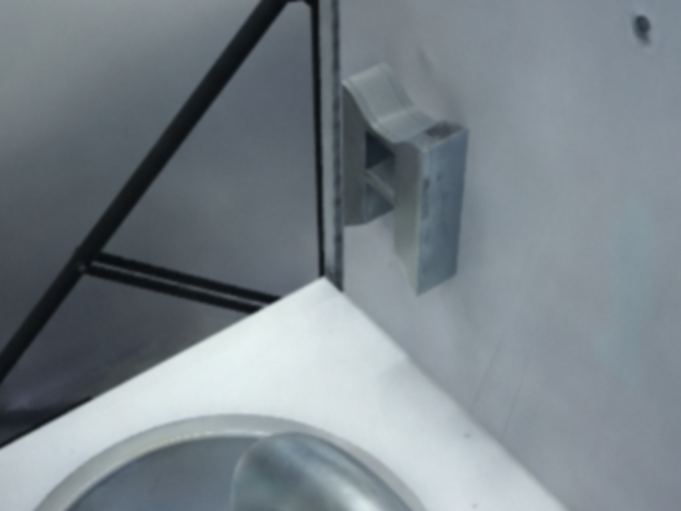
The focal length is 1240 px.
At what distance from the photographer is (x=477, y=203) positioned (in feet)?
1.385

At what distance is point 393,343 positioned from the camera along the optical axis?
1.718 feet

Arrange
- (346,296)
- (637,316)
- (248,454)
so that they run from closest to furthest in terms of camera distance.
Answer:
(248,454), (637,316), (346,296)

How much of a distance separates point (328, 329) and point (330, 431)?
0.054m

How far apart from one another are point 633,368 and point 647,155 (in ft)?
0.264

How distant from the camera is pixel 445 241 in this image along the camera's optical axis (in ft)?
1.436

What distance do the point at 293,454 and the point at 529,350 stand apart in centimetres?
16.7

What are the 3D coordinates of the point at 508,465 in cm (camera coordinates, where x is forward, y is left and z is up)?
(47.9, -6.4, -8.1)

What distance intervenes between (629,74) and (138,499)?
0.265 metres

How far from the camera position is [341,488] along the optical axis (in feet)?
0.907

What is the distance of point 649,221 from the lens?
1.154ft

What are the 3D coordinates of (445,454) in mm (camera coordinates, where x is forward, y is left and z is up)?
(483, -41, -77)

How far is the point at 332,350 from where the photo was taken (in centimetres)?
52.1

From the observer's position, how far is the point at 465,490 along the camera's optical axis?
47.1 cm

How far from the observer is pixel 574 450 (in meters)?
0.442

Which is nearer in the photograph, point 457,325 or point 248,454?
point 248,454

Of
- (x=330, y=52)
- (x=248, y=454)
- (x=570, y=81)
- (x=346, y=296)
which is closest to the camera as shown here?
(x=248, y=454)

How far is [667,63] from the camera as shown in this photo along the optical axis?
0.318 meters

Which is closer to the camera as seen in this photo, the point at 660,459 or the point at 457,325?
the point at 660,459

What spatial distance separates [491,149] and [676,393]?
0.095 metres

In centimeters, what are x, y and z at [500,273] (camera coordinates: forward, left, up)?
(43.0, -5.5, -0.6)

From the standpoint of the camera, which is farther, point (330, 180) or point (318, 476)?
point (330, 180)
